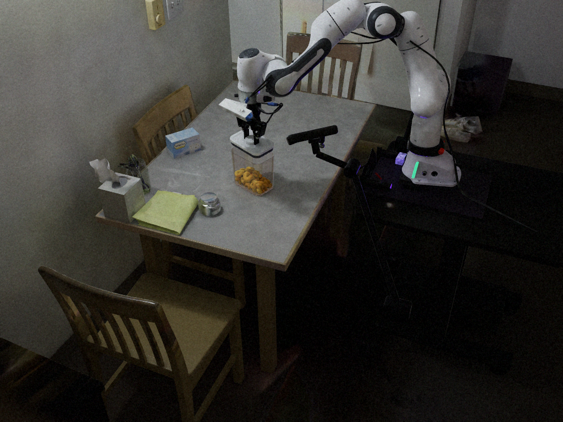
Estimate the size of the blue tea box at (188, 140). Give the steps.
Physical size ≈ 14.4 cm
Endpoints: (167, 147), (200, 137)
Apparent size = √((200 - 167)² + (147 - 137)²) = 34 px
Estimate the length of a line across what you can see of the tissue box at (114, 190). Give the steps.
Physical size ≈ 15.4 cm
Endpoints: (99, 195), (141, 183)
Apparent size = √((141 - 99)² + (195 - 183)²) = 44 px
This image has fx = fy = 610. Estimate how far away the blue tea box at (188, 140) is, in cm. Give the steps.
Depth = focal length · physical size / apparent size = 610 · 14.4 / 34 = 258.4 cm
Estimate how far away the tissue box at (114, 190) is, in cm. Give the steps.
Depth = focal length · physical size / apparent size = 610 · 15.4 / 44 = 213.5 cm
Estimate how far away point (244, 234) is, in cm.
215.6
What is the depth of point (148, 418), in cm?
243.3
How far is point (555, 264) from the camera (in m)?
2.052
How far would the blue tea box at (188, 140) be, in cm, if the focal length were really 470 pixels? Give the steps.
Depth = focal length · physical size / apparent size = 470 · 14.4 / 34 = 199.1 cm
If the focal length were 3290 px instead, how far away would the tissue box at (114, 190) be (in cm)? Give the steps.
Depth = focal length · physical size / apparent size = 3290 · 15.4 / 44 = 1151.5 cm
